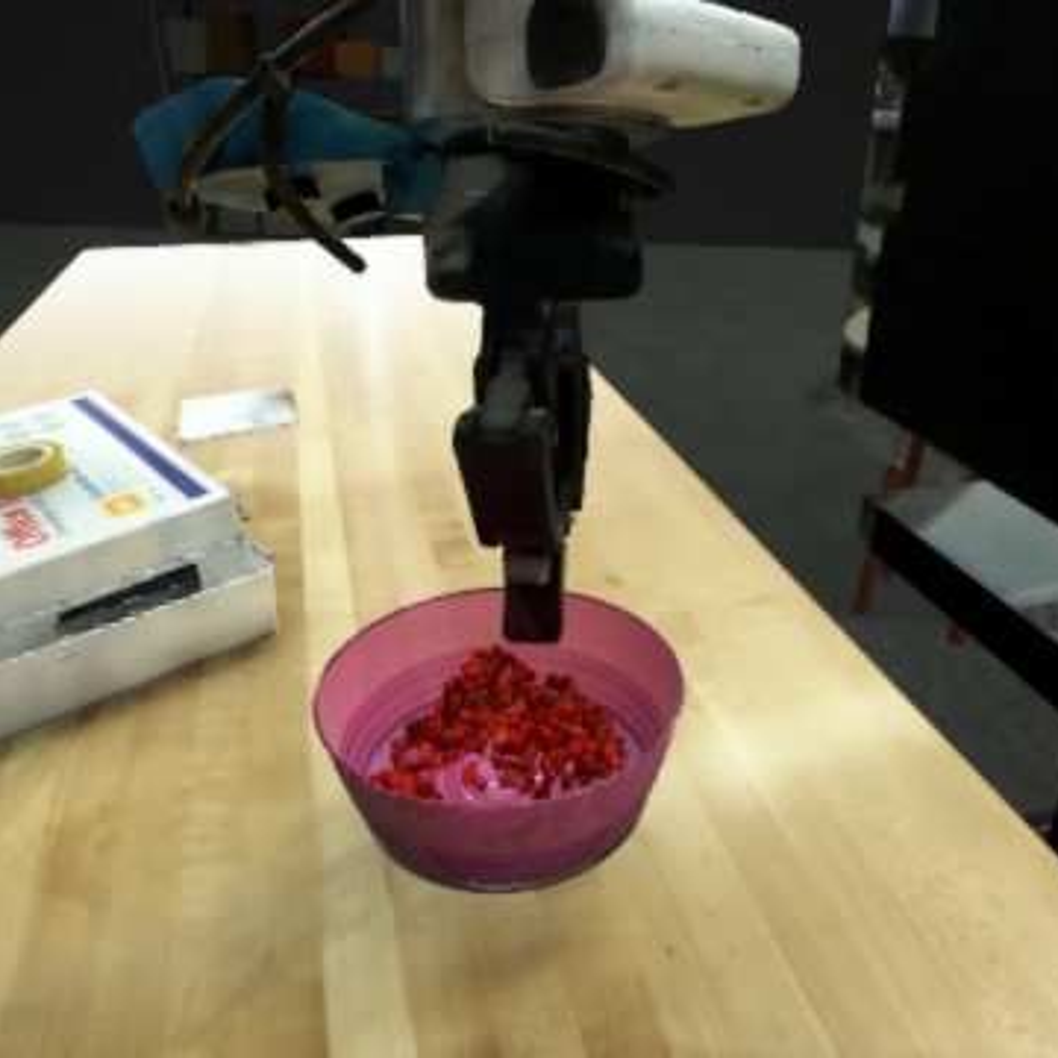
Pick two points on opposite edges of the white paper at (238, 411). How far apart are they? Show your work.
Actual span ≈ 9.8 cm
Opposite edges: (179, 421), (295, 402)
Span in pixels = √((295 − 179)² + (421 − 402)²) = 118 px
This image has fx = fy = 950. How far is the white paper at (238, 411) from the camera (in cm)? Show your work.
Depth = focal length × actual span ÷ span in pixels = 950 × 9.8 ÷ 118 = 78.9 cm
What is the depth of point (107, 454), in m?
0.54
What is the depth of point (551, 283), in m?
0.29
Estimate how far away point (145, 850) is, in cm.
37.9
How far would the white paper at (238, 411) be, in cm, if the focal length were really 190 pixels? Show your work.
Depth = focal length × actual span ÷ span in pixels = 190 × 9.8 ÷ 118 = 15.8 cm
